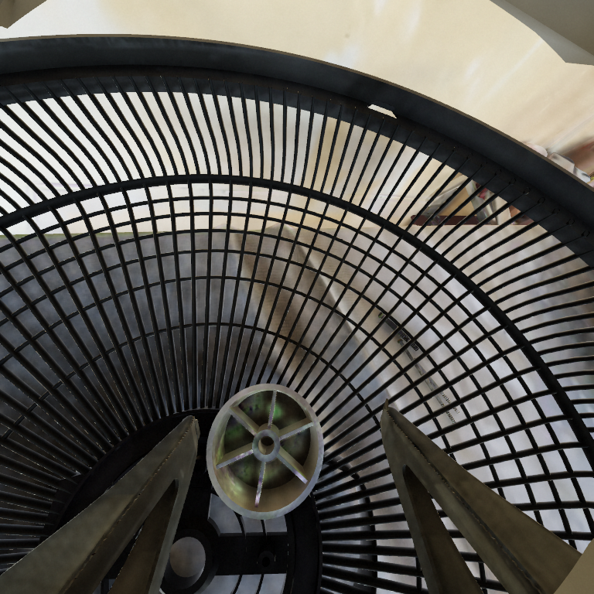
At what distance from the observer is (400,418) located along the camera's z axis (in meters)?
0.086

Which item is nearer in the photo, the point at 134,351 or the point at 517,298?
the point at 134,351

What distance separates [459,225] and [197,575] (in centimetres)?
21.4

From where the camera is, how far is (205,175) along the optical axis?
0.466ft

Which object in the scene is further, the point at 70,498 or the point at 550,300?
the point at 550,300

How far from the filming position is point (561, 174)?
0.291 feet

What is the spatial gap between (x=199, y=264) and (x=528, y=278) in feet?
1.254

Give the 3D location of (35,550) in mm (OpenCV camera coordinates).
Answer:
(-51, 50, 44)

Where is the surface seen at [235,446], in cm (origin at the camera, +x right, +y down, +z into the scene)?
(-3.1, 7.6, 11.3)

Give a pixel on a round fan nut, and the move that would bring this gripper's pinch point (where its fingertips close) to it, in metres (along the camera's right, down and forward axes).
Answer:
(269, 431), offset (-0.011, 0.010, 0.010)

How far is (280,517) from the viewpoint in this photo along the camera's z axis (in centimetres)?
14.0

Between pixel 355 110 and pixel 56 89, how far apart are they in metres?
0.132

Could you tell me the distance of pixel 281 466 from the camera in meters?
0.112

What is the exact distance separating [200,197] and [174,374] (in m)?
0.110

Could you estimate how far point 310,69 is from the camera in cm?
10.0

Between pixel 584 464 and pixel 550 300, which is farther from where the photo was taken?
pixel 550 300

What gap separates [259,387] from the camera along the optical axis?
4.31 inches

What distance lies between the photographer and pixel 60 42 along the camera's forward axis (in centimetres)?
9.1
